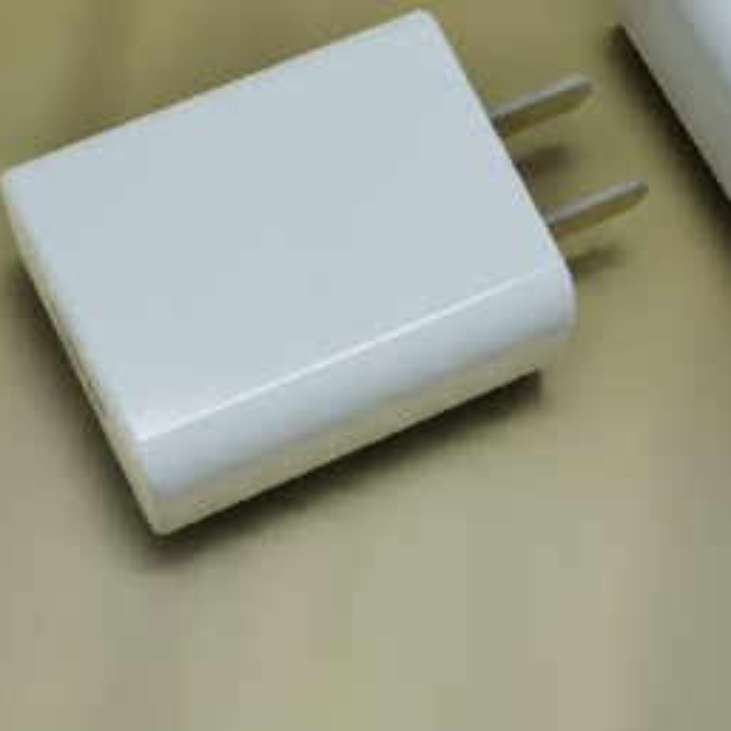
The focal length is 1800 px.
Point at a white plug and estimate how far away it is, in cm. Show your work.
Pixel: (354, 169)
Edge pixels: (71, 359), (511, 164)
Span in pixels = sqrt((511 - 71)^2 + (359 - 164)^2) = 481 px
Real span ≈ 4.7 cm
Distance from the camera = focal length * real span / span in pixels = 1800 * 4.7 / 481 = 17.6 cm
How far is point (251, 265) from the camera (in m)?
0.170
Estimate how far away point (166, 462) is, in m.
0.166
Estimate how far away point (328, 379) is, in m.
0.169
